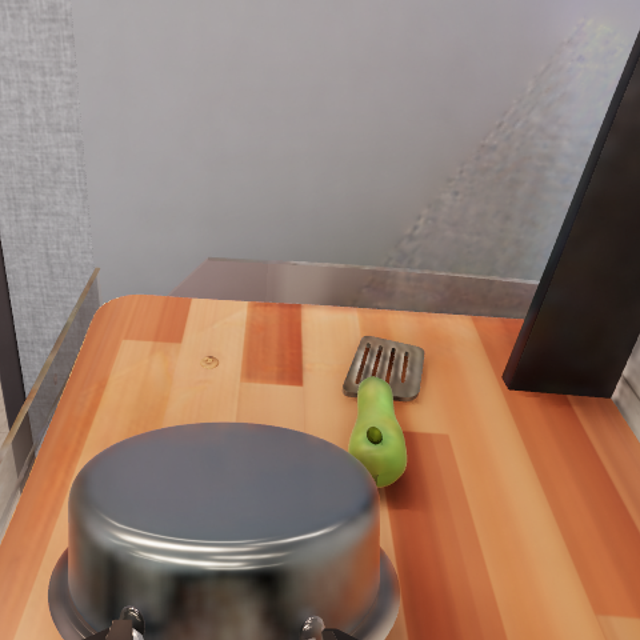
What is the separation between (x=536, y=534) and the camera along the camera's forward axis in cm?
24.6

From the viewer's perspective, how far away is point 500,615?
0.717 feet

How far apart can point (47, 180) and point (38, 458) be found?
223 millimetres

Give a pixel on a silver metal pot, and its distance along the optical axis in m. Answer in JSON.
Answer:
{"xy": [258, 552], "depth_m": 0.145}

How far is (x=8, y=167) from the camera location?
384 mm

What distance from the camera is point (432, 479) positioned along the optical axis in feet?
0.850

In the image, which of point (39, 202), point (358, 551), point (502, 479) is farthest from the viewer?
point (39, 202)

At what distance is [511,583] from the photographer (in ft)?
0.749

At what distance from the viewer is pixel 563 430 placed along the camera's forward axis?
290 millimetres

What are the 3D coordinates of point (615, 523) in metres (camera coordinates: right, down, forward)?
(0.102, 0.070, 0.254)

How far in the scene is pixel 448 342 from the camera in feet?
1.088

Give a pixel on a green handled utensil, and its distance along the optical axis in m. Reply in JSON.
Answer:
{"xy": [376, 434], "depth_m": 0.240}

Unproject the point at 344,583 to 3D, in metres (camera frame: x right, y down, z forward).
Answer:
(0.004, 0.061, 0.159)

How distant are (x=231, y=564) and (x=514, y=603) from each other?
11.8cm

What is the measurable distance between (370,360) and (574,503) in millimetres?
97

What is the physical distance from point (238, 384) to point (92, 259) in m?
0.198

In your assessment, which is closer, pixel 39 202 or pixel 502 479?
pixel 502 479

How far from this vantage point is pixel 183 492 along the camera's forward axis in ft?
0.549
